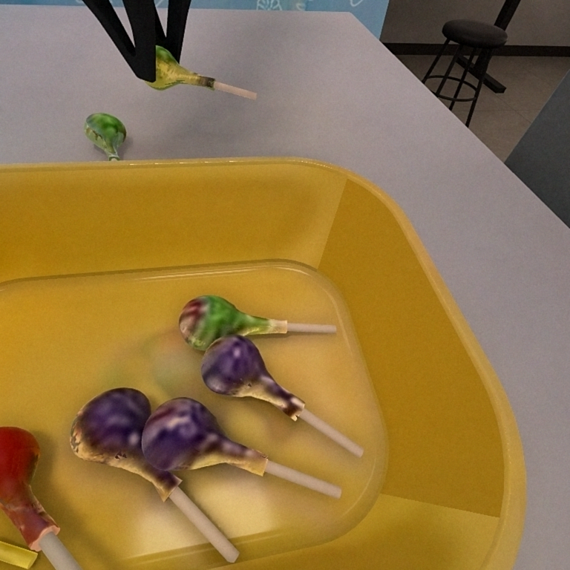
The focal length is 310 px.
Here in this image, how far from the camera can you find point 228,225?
169 mm

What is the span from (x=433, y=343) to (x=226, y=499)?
100mm

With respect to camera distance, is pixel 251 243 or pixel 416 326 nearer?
pixel 416 326

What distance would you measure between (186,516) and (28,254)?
0.149 metres

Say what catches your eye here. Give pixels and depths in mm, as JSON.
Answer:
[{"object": "green lollipop", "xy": [105, 133], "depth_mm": 245}, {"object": "purple lollipop", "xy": [111, 425], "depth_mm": 114}]

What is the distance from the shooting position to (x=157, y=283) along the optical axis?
7.08 inches

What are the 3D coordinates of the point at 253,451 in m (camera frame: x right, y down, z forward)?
(-0.013, 0.067, 0.124)

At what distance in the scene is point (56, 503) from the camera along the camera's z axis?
0.386 feet

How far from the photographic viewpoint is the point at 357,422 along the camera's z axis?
0.466 ft

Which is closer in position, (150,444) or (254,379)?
(150,444)

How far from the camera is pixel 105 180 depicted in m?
0.141

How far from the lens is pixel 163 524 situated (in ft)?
0.381

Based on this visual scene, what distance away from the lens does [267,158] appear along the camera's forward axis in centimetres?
14.8

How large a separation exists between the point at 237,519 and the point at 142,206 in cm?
14.4

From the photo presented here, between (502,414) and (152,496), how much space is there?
0.127 metres

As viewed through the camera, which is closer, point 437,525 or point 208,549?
point 437,525

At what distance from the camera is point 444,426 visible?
0.340 feet

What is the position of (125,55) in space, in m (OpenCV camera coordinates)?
(-0.101, -0.145, 0.194)
